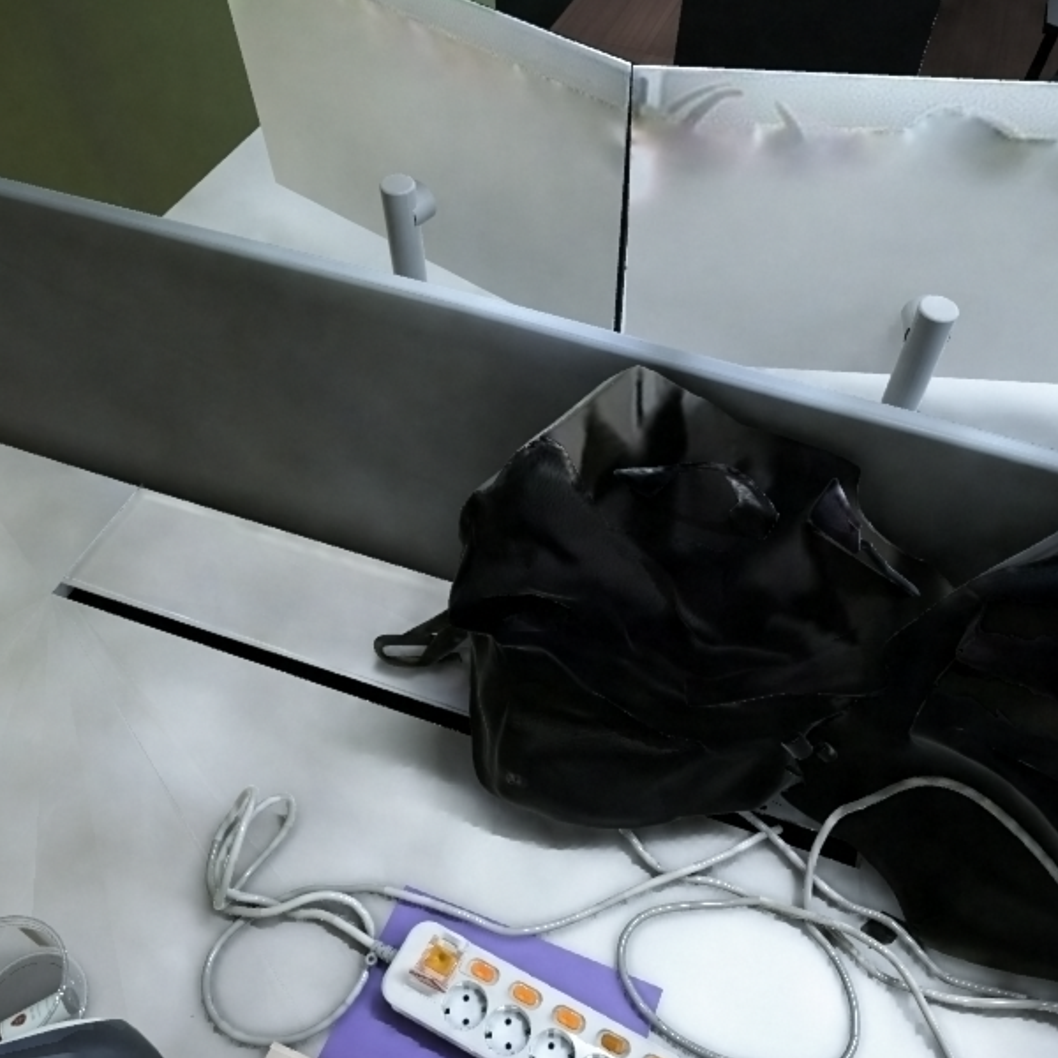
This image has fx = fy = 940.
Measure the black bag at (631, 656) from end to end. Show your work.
Real span ≈ 41.2 cm
Endpoints: (523, 809), (787, 437)
Apparent span = √((787 − 523)² + (809 − 437)²) = 456 px
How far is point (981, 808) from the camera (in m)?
0.850
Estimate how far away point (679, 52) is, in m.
1.834
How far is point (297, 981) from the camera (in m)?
0.855
